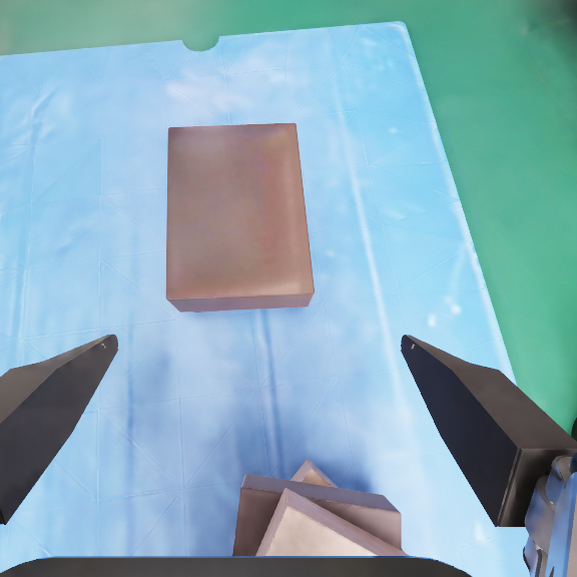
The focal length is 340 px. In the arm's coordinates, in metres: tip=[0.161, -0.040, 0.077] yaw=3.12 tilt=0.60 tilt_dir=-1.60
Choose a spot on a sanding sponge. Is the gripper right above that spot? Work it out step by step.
Sanding sponge: at (213, 237)
Spot straight below the gripper: (266, 350)
Gap right in the image ~ -0.026 m
Gap up in the image ~ 0.053 m
Image right, in the arm's axes = (cos(yaw), sin(yaw)) = (cos(3.12), sin(3.12)) = (-1.000, 0.022)
Image up, in the arm's axes = (-sin(yaw), cos(yaw)) = (-0.022, -1.000)
Move = gap right * image right + gap up * image up = -0.026 * (-1.000, 0.022) + 0.053 * (-0.022, -1.000) = (0.025, -0.054) m
Target = tip + move = (0.161, -0.040) + (0.025, -0.054) = (0.186, -0.094) m
Length of the move = sqrt(0.025**2 + (-0.054)**2) = 0.060 m
Lined up (within 0.02 m)? 0.060 >= 0.02, so no
